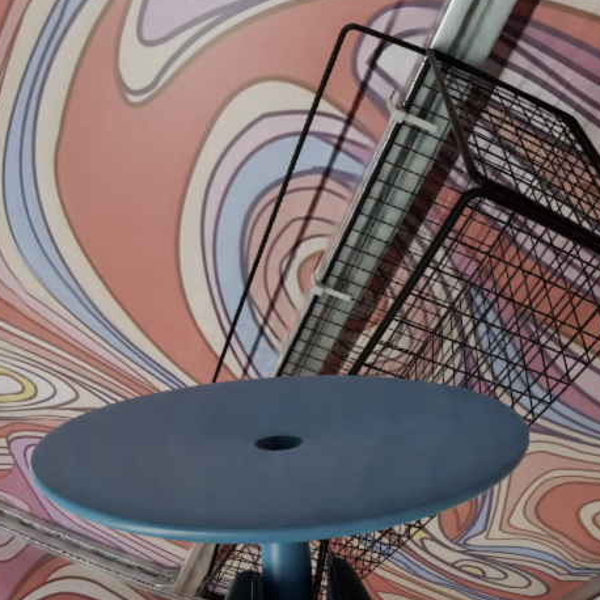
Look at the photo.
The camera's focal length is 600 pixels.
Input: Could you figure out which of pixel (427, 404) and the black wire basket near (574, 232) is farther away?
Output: black wire basket near (574, 232)
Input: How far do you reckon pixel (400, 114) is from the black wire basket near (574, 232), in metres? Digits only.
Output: 0.152
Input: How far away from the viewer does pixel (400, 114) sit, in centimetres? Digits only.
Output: 30.4
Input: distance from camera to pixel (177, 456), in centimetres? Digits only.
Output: 8.2
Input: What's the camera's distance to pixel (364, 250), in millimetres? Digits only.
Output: 382
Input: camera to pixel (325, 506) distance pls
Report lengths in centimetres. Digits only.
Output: 5.9
